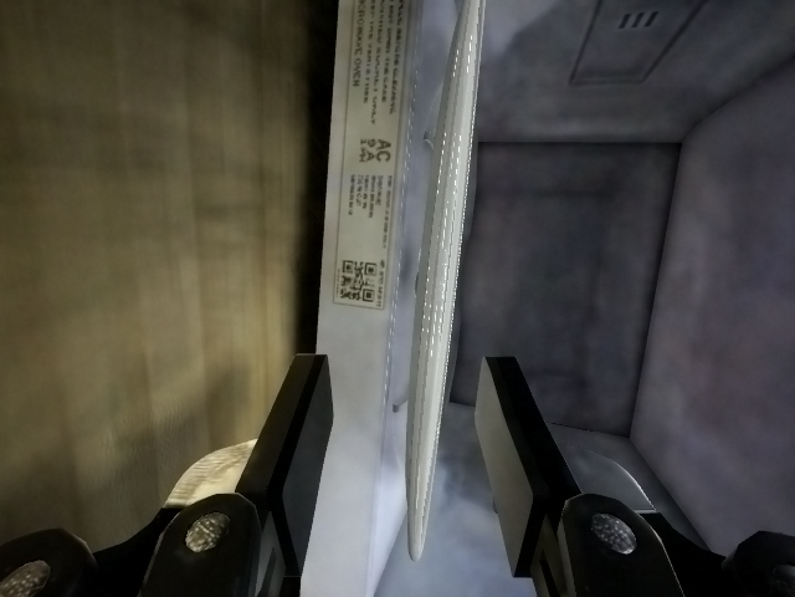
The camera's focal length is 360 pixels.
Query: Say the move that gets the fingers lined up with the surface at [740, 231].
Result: right by 0.20m, up by 0.00m
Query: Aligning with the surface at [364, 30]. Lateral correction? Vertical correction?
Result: left by 0.01m, up by 0.09m
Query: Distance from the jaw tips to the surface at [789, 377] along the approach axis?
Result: about 0.06m
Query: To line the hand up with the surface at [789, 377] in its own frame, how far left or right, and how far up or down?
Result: right by 0.18m, down by 0.04m
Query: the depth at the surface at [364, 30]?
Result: about 0.13m
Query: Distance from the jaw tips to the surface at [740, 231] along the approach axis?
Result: about 0.14m
